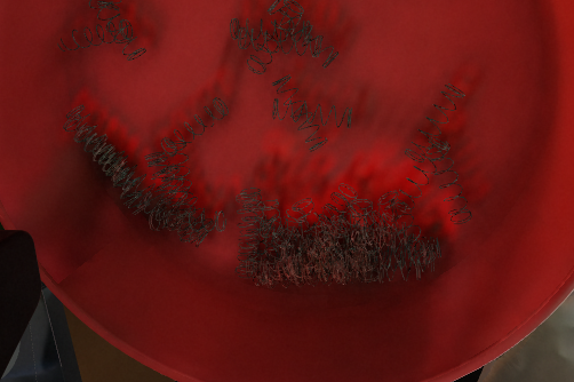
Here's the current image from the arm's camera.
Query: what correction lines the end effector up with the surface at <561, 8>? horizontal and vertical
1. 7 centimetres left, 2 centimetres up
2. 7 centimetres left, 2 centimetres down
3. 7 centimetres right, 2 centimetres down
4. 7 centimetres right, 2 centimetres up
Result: 4
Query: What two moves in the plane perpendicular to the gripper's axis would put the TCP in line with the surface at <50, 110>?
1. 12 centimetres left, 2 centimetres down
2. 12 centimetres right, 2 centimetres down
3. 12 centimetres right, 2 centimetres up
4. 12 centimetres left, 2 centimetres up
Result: 1
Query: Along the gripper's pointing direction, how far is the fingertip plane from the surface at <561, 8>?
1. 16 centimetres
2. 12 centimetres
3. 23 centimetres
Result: 2
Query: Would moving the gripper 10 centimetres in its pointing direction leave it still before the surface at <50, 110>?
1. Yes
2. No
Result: 1
